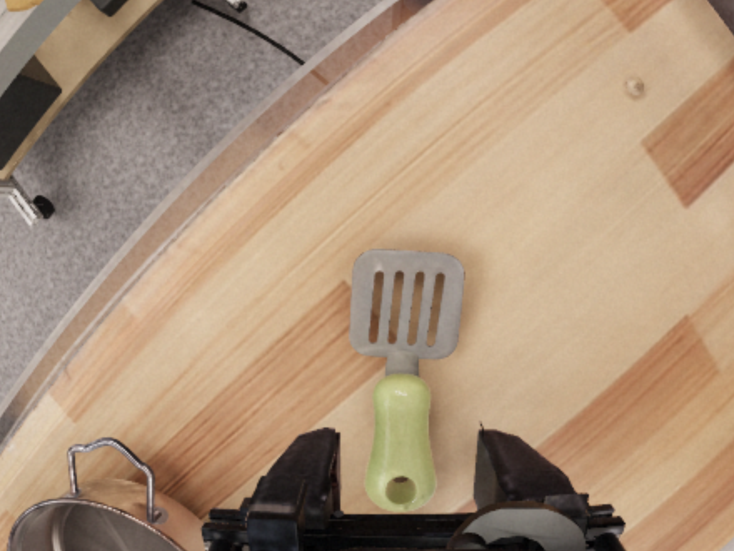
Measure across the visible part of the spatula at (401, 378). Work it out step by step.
True size ~ 8.4 cm
Opposite edges: (393, 512), (410, 250)
Size in pixels = sqrt((410 - 393)**2 + (512 - 250)**2) = 263 px
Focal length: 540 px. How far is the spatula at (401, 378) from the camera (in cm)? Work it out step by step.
Distance = focal length * true size / size in pixels = 540 * 8.4 / 263 = 17.2 cm
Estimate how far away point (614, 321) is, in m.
0.175
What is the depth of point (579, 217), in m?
0.168
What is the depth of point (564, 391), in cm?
18.1
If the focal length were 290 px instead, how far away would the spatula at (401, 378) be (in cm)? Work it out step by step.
Distance = focal length * true size / size in pixels = 290 * 8.4 / 263 = 9.3 cm
